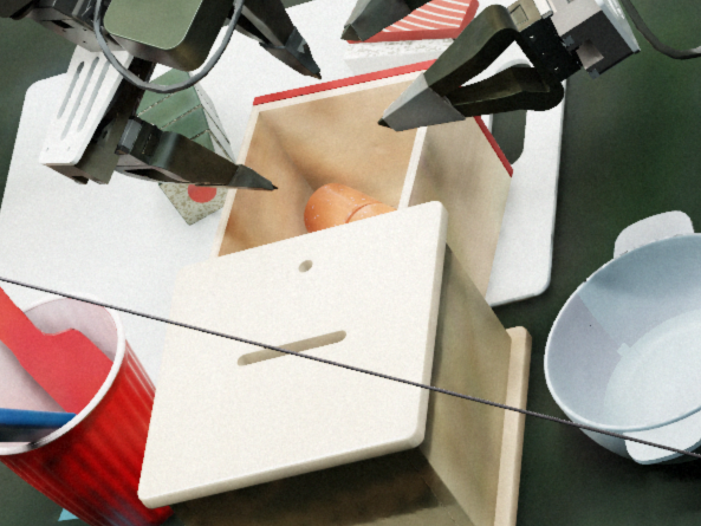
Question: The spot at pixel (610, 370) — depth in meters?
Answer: ~1.74 m.

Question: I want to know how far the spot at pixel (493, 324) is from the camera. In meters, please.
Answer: ~1.78 m.

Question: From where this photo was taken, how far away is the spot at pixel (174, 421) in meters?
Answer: ~1.72 m.

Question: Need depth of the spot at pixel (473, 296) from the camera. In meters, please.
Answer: ~1.76 m.

